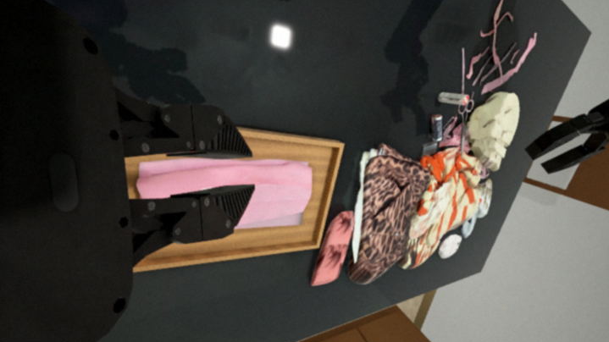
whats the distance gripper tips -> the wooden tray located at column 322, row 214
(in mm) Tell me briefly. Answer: Something like 304 millimeters.
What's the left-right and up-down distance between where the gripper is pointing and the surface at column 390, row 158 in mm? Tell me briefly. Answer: That's 175 millimeters right and 18 millimeters up.
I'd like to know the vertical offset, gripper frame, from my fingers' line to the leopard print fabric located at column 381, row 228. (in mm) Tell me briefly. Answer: The leopard print fabric located at column 381, row 228 is 134 millimeters down.
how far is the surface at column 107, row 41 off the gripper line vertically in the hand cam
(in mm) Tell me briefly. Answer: Approximately 141 millimeters up.
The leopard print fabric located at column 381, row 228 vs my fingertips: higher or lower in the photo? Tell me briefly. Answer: The leopard print fabric located at column 381, row 228 is lower in the photo.
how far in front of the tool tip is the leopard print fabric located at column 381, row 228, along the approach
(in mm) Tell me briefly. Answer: Approximately 359 millimeters.
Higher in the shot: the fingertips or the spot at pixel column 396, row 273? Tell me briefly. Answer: In the shot, the fingertips appear higher than the spot at pixel column 396, row 273.
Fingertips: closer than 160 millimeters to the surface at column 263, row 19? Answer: no
